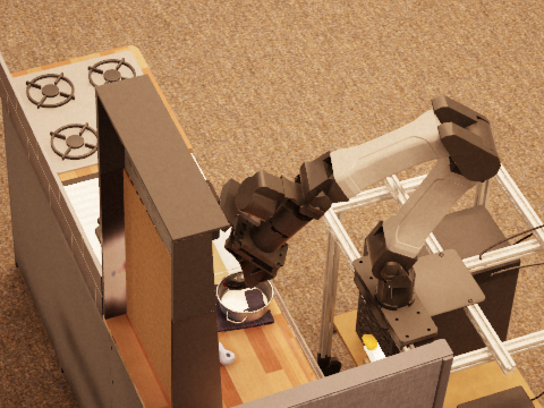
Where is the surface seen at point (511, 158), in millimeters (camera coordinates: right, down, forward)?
(529, -101, 4344)

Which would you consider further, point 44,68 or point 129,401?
point 44,68

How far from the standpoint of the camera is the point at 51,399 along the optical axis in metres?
3.823

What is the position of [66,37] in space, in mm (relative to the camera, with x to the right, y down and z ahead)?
(-478, -386, 4571)

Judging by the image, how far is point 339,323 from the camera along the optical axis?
3.765 m

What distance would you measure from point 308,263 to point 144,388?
0.968 meters

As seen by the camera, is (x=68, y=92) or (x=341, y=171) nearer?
(x=341, y=171)

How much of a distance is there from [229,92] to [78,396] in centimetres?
97.6

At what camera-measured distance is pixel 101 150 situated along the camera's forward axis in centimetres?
301.3

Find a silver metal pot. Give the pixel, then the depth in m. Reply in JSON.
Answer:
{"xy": [231, 302], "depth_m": 3.316}

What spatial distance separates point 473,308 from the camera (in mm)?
3344

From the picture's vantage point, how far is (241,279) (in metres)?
3.273

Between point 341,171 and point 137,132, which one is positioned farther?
point 341,171

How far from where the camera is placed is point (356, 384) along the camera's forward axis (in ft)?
9.526

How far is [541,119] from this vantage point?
4435 mm

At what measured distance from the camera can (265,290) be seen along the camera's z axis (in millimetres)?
3329

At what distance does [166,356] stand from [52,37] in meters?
1.614

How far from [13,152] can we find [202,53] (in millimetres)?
892
